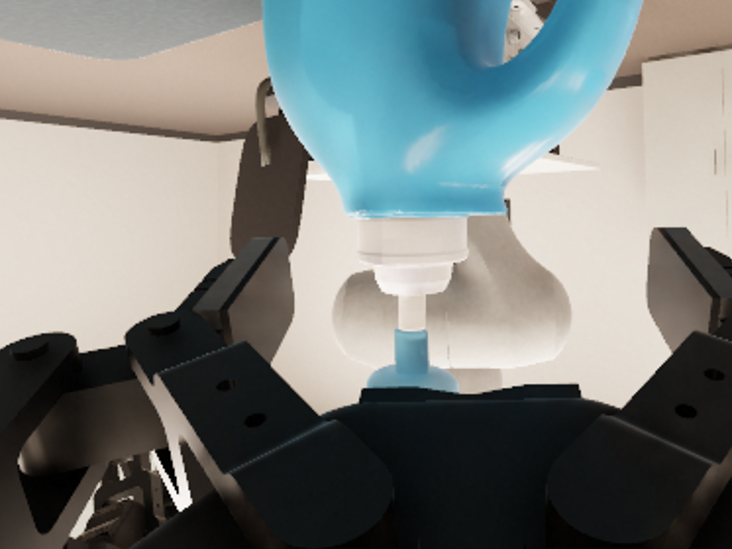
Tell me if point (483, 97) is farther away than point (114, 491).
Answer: nope
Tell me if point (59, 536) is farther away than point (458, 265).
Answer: nope
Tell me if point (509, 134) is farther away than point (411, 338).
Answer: nope
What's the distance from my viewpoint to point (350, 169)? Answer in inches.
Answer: That's 7.5 inches.
